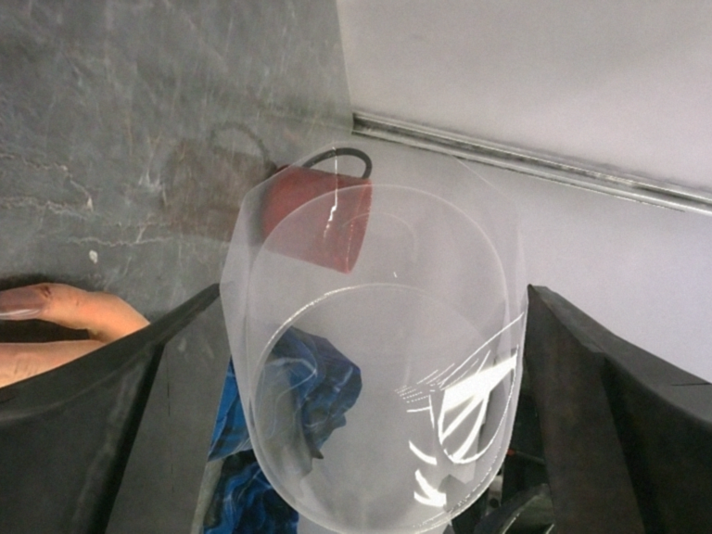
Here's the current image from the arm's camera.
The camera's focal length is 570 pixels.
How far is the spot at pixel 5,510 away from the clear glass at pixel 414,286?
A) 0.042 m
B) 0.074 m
B
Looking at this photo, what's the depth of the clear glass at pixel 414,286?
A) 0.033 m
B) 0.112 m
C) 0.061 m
B
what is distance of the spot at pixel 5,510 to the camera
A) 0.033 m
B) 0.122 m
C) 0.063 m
C
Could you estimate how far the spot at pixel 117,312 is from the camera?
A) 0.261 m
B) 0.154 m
A
